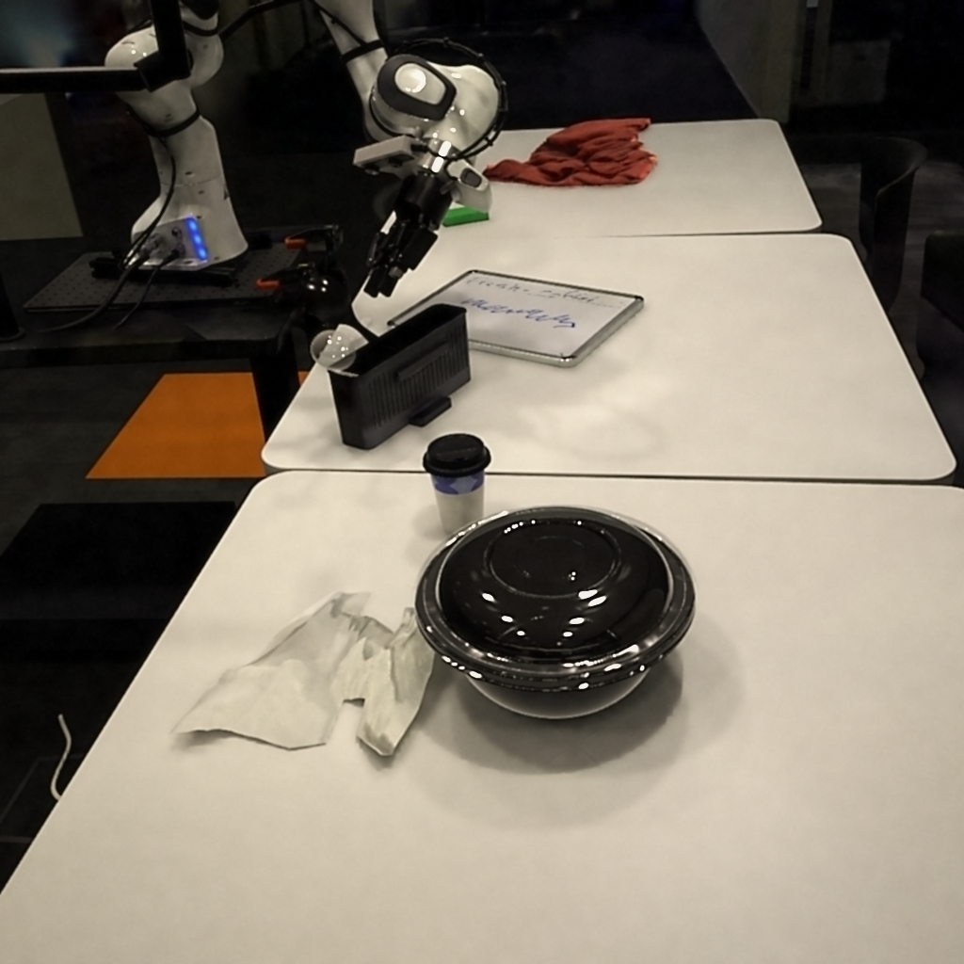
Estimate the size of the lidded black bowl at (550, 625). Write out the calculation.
Real size ≈ 26.5 cm
Opposite edges: (411, 597), (698, 597)
Size in pixels = 698 - 411 = 287 px
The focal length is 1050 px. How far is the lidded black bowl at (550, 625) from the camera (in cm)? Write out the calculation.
Depth = focal length × real size / size in pixels = 1050 × 26.5 / 287 = 97.0 cm
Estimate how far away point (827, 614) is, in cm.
108.1
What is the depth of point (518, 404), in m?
1.52
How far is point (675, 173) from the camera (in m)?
2.45
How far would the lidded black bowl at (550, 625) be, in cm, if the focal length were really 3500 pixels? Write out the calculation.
Depth = focal length × real size / size in pixels = 3500 × 26.5 / 287 = 323.2 cm
